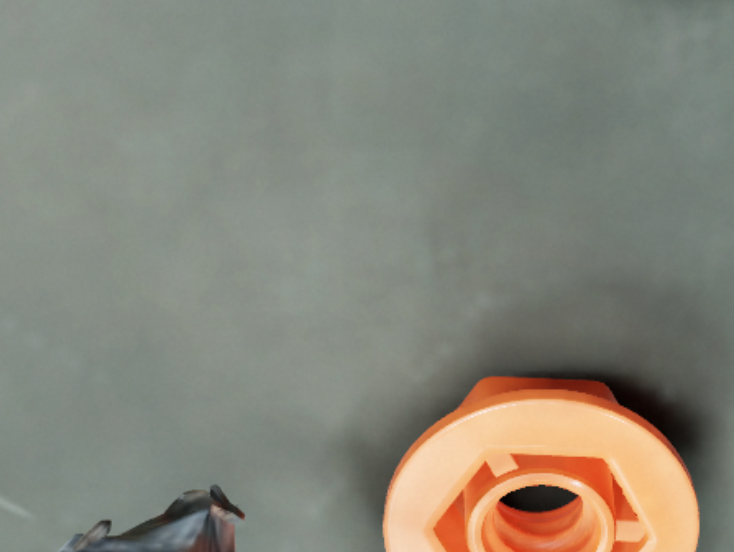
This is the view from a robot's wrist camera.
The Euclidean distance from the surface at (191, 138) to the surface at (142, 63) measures 9 millimeters.
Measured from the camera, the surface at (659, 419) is 171 millimeters away.
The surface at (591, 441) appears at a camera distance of 156 millimeters.
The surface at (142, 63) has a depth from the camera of 155 millimeters.
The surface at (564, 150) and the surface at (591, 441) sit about 30 millimeters from each other.
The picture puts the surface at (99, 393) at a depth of 174 millimeters.
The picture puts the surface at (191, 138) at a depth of 159 millimeters.
